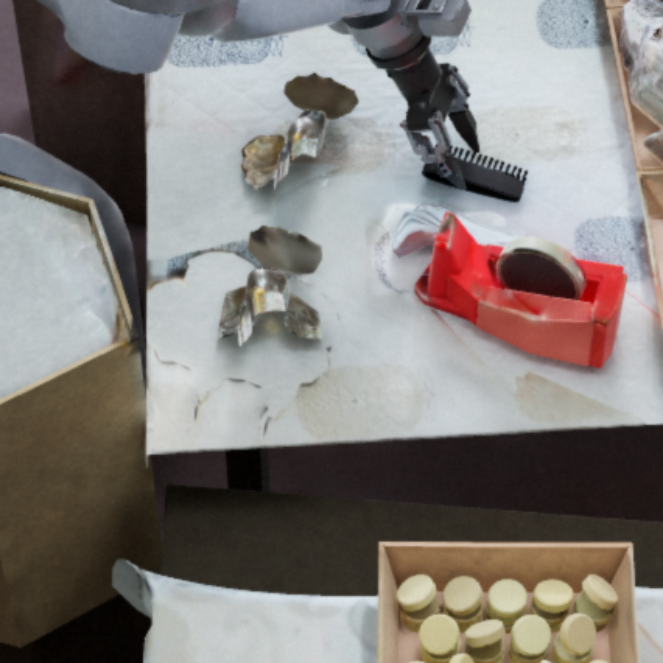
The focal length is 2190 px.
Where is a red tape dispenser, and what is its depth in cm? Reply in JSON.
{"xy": [466, 285], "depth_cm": 222.0}
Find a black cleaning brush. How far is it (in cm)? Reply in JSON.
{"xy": [506, 190], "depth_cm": 235.5}
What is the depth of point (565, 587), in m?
2.01
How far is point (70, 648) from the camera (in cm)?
239.4
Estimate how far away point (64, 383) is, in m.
2.03
